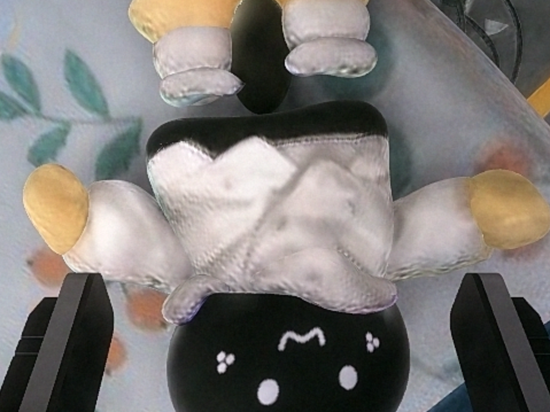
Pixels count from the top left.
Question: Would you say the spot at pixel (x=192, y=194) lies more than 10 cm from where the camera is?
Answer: yes

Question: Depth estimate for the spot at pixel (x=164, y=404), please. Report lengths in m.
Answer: roughly 0.257 m

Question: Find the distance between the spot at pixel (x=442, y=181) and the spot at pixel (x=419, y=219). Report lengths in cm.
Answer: roughly 1.6 cm

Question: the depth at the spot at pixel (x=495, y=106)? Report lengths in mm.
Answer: roughly 211 mm

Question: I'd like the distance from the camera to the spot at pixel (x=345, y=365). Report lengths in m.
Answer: roughly 0.158 m

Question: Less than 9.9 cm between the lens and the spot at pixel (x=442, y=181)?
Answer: no

